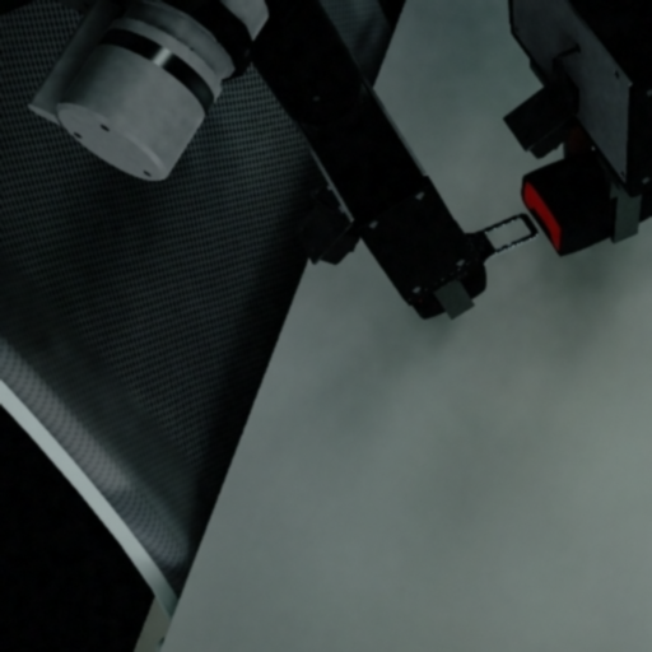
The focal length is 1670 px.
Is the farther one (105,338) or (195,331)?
(195,331)

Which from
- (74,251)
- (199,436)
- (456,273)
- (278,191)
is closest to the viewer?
(456,273)

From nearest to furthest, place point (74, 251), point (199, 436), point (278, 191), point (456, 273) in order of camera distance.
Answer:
1. point (456, 273)
2. point (74, 251)
3. point (199, 436)
4. point (278, 191)

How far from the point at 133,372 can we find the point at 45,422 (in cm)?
8.7

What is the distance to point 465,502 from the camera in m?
0.959

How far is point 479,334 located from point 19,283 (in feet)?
0.967

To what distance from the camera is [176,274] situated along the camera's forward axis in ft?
3.320

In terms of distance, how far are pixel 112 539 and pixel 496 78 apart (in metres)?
0.870

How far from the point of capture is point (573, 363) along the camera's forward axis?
100.4 cm

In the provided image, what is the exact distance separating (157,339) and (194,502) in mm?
99

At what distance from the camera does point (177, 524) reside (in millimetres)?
962

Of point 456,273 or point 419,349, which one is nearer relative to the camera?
point 456,273

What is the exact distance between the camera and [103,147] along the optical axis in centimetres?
72.5

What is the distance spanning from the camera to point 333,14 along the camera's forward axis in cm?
114.4

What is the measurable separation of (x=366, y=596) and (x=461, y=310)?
0.174 metres

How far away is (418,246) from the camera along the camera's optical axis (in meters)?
0.842

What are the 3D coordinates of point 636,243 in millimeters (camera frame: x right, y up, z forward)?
(194, 52, 1050)

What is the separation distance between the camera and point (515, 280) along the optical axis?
1045 mm

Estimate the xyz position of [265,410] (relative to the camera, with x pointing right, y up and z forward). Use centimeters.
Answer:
(-3.7, -5.1, 101.2)

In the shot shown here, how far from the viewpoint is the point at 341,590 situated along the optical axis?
937 millimetres

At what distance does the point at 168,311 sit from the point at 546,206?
0.232 meters

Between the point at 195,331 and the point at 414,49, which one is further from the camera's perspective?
the point at 414,49

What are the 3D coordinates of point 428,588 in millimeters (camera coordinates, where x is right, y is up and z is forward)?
(57, -146, 931)
